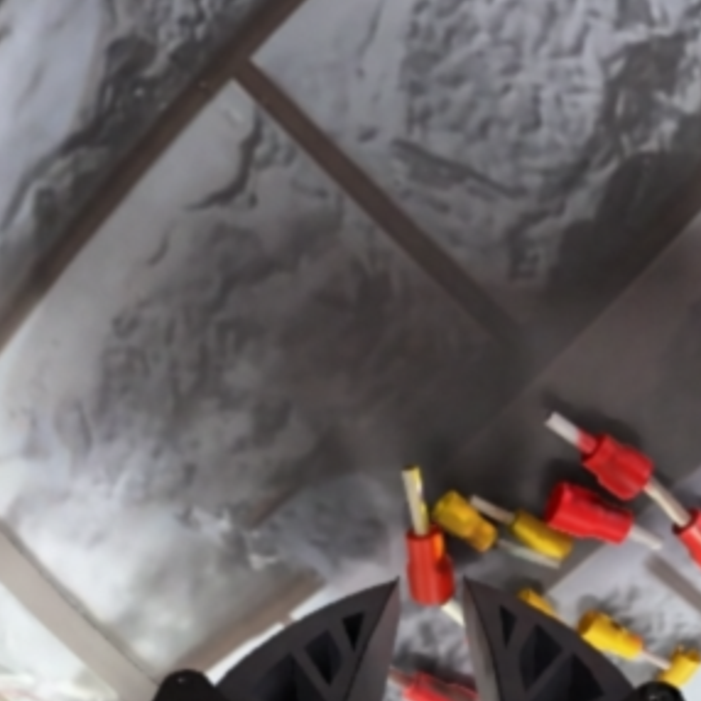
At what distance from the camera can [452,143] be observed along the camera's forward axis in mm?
152

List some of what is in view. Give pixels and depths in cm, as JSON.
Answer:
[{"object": "red ferrule", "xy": [432, 572], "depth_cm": 16.6}, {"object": "yellow ferrule", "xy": [454, 523], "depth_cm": 16.4}]

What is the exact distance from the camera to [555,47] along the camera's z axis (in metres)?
0.144

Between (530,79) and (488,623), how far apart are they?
11.0 centimetres

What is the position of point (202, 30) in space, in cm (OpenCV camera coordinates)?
(-3.4, -6.8, 15.4)

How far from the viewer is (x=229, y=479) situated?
178 millimetres

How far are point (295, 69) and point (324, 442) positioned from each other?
0.269 ft

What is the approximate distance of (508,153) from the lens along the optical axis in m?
0.151

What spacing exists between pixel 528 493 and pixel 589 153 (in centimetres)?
7.7

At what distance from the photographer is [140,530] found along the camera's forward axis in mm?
186

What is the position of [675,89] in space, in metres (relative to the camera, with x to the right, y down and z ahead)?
(0.068, -0.054, 0.143)

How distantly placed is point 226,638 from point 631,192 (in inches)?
5.82

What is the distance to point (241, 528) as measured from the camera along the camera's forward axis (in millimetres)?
181

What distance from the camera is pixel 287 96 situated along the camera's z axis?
6.09 inches

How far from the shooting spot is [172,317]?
0.559 ft
